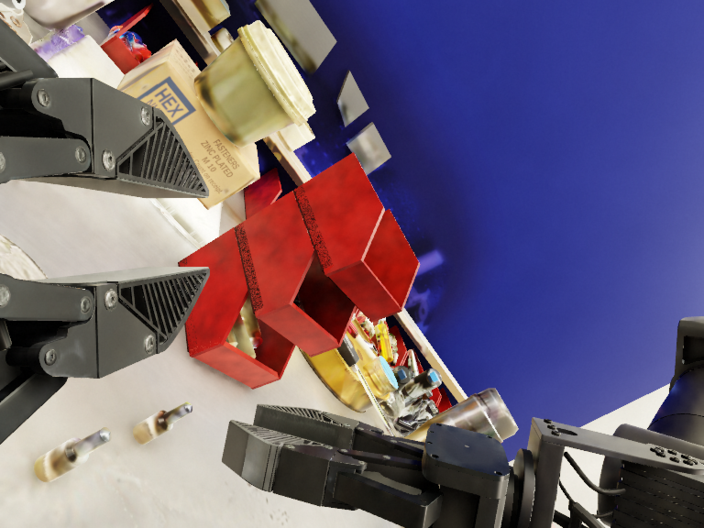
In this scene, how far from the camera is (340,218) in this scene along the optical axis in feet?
1.477

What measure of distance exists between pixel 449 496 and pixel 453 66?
763 millimetres

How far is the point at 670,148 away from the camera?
1056 mm

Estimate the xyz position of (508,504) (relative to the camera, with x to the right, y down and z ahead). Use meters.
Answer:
(0.088, 0.135, 0.273)

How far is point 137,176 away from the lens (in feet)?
0.474

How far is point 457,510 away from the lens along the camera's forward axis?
0.884 feet

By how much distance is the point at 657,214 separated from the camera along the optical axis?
1160 millimetres

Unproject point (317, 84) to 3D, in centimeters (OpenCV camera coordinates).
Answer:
(-5.8, -30.4, 82.6)

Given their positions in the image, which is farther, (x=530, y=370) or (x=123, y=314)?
(x=530, y=370)

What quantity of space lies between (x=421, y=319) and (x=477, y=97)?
544 mm

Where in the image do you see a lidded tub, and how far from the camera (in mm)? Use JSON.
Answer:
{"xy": [262, 115], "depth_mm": 564}

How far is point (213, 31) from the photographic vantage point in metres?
0.748

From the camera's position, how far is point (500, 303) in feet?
4.041

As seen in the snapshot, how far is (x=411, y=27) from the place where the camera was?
2.634 ft

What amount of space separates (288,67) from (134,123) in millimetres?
444

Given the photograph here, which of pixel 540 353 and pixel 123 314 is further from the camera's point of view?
pixel 540 353

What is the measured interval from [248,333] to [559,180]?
80.2 centimetres

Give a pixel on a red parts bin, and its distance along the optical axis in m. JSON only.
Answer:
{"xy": [312, 324], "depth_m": 0.456}

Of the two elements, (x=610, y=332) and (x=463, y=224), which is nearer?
(x=463, y=224)
